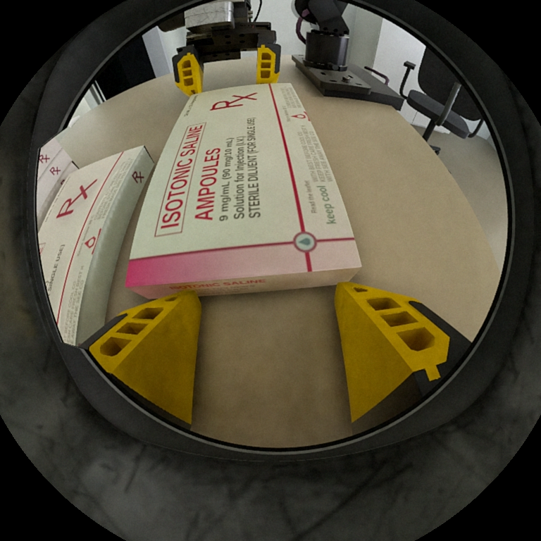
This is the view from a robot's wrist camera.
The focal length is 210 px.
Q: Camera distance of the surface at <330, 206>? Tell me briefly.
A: It's about 98 mm away.
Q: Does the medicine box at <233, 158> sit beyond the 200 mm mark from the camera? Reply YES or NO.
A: NO
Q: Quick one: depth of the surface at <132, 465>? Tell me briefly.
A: I'd estimate 10 mm.
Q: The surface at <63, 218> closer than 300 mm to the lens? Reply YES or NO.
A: YES
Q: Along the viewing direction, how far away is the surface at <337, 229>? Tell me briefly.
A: 93 mm or so.
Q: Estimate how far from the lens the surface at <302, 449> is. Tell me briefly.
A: Depth: 12 mm.
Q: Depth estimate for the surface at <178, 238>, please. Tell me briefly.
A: I'd say 95 mm.
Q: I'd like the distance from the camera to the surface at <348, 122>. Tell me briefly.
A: 170 mm.
